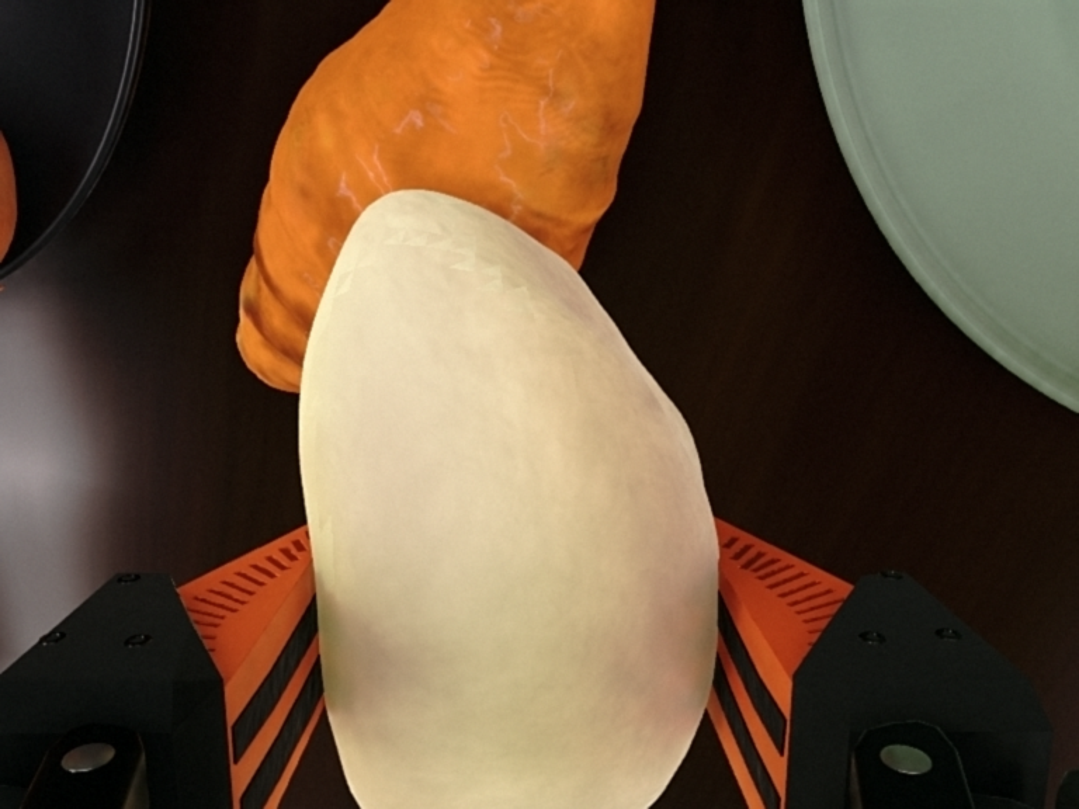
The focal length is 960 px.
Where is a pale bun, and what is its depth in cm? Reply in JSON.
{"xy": [569, 506], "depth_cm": 12.0}
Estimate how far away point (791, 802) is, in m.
0.112
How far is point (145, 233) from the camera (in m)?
0.259
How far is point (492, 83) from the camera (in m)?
0.179
